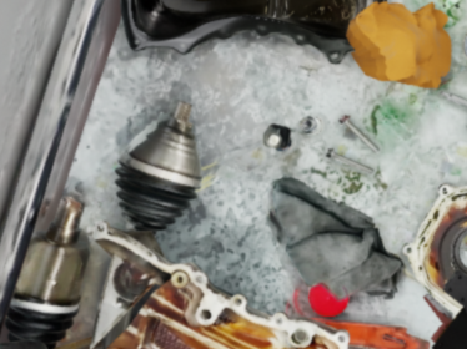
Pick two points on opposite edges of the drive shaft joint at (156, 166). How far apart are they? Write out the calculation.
True span ≈ 13.4 cm
Edges: (152, 122), (164, 230)
Apparent span = √((164 - 152)² + (230 - 122)²) = 109 px
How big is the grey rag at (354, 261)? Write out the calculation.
True span ≈ 17.6 cm
Edges: (277, 217), (396, 286)
Apparent span = √((396 - 277)² + (286 - 217)²) = 138 px
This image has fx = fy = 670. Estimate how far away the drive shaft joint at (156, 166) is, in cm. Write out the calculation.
Depth = focal length × true span / apparent span = 670 × 13.4 / 109 = 82.4 cm
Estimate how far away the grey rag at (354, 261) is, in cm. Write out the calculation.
Depth = focal length × true span / apparent span = 670 × 17.6 / 138 = 85.4 cm
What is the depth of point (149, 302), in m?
0.758
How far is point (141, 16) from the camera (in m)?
0.839
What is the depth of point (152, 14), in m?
0.851
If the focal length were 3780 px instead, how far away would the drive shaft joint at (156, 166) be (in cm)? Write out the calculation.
Depth = focal length × true span / apparent span = 3780 × 13.4 / 109 = 464.7 cm
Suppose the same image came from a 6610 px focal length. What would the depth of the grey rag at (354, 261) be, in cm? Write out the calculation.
Depth = focal length × true span / apparent span = 6610 × 17.6 / 138 = 843.0 cm
